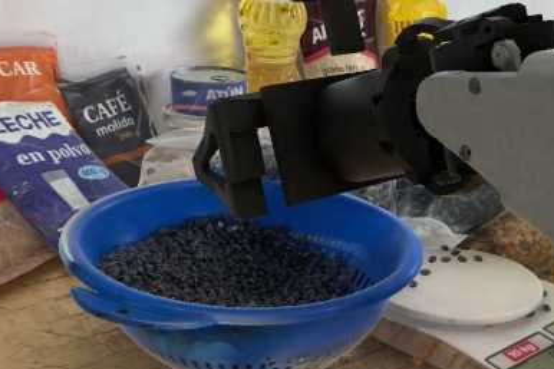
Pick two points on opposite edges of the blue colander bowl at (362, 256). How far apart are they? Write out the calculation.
Actual span ~ 20.3 cm
Edge pixels: (83, 283), (395, 293)
Span in pixels = sqrt((395 - 83)**2 + (293 - 283)**2) = 312 px
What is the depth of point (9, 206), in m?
0.874
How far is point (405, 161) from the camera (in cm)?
49.5
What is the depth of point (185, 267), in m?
0.757
